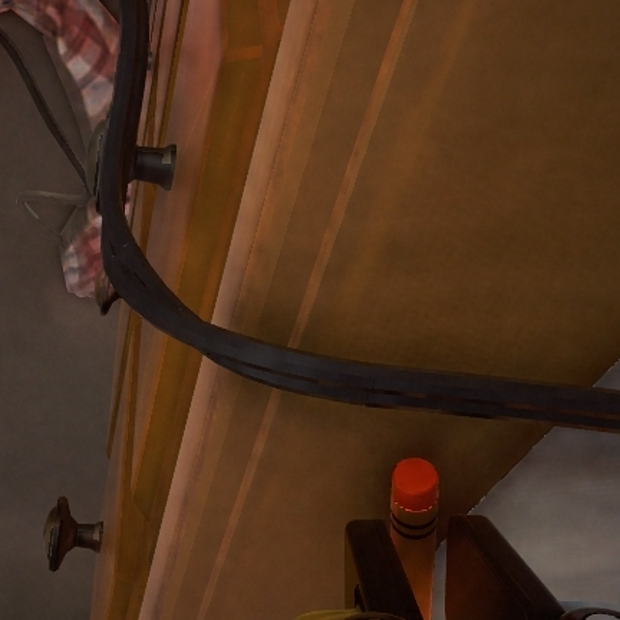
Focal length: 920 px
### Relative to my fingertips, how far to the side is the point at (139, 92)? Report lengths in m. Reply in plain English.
The sideways correction needed to align the end effector with the point at (139, 92) is 0.048m left.

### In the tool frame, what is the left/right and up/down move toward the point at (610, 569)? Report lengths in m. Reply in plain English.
The in-plane displacement from the gripper axis to the point at (610, 569) amounts to 0.044m right and 0.010m down.

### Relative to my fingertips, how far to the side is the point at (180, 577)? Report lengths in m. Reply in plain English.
The sideways correction needed to align the end effector with the point at (180, 577) is 0.041m left.

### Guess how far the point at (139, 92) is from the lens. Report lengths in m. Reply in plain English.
From the viewpoint of this photo, the point at (139, 92) is 0.178m away.

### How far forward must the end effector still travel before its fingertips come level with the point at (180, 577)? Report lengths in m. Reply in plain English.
The axial distance from the jaws to the point at (180, 577) is 0.029m.

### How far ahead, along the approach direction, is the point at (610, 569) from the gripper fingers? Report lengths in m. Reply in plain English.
Along where the gripper points, the separation between its tips and the point at (610, 569) is 0.020m.

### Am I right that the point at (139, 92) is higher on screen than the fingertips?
Yes.

